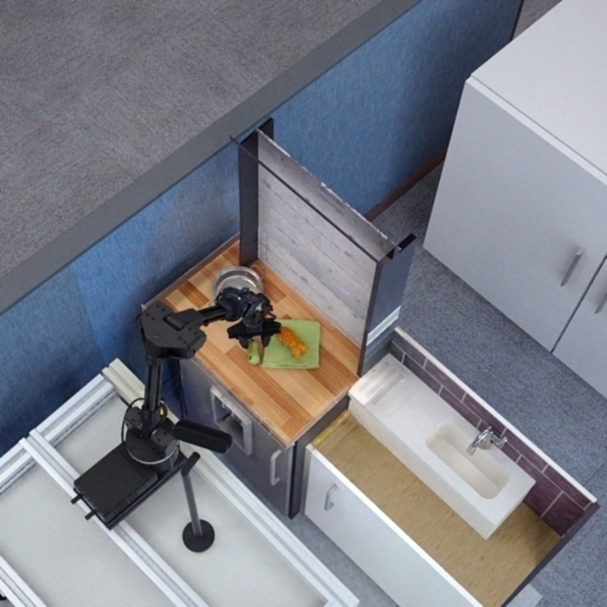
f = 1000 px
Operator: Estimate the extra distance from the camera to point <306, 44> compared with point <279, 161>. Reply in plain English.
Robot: Around 1.40 metres deeper.
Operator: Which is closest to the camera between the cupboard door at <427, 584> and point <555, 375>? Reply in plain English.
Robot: The cupboard door at <427, 584>.
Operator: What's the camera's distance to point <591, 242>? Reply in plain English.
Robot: I'd estimate 2.17 metres.
